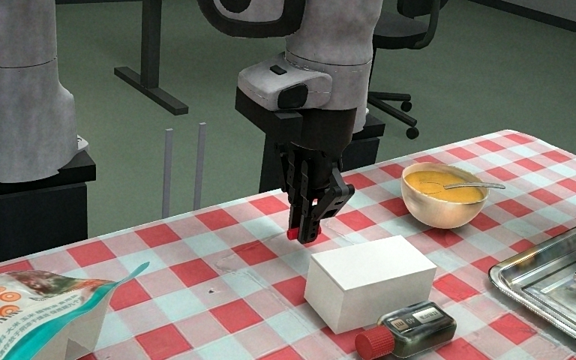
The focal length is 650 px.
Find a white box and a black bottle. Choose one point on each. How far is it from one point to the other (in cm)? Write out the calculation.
White box: pixel (338, 278), depth ≈ 62.7 cm
Black bottle: pixel (432, 328), depth ≈ 62.5 cm
Gap across the image ≈ 10.2 cm
Depth gap = 62.7 - 62.5 = 0.2 cm
Distance = √(gap across the image² + depth gap²) = √(10.2² + 0.2²) = 10.2 cm
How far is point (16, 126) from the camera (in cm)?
76.6
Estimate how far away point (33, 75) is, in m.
0.755
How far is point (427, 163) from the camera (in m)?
0.900
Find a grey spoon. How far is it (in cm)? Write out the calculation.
Position in the image: (478, 184)
Opposite edges: (443, 186), (503, 185)
Span in pixels = √((503 - 443)² + (186 - 185)²) = 60 px
Real span ≈ 8.0 cm
Depth = focal length × real span / span in pixels = 650 × 8.0 / 60 = 86.7 cm
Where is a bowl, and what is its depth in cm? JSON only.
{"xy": [443, 209], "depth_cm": 80.8}
